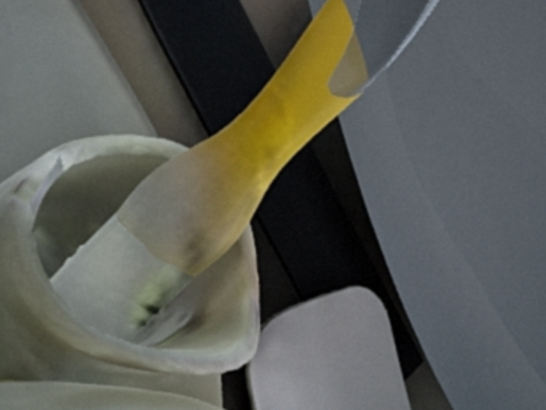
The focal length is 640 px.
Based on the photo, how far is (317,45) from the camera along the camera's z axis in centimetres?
14.2

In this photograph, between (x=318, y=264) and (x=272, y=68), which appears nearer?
(x=318, y=264)

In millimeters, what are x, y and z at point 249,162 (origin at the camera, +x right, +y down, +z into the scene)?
(-5, -10, 148)

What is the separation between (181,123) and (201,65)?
0.027 metres

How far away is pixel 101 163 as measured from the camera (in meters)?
0.161

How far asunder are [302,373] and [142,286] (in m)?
0.084

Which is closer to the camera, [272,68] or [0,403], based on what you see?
[0,403]

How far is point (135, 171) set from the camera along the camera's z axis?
172 mm

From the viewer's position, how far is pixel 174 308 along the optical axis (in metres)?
0.179

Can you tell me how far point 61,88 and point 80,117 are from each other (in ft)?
0.035

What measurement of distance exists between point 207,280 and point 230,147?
42 mm

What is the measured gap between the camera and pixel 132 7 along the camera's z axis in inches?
9.67

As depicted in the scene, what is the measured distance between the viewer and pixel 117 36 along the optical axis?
0.237 m

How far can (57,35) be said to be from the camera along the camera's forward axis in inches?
8.64

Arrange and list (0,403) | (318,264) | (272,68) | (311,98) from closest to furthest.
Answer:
1. (0,403)
2. (311,98)
3. (318,264)
4. (272,68)

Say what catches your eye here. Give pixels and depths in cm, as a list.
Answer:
- yellow brush (226,189): 14.9 cm
- black strip (207,42): 25.8 cm

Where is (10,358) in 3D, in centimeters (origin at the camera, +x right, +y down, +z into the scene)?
(-5.4, 3.2, 13.5)

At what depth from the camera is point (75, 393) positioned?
81mm
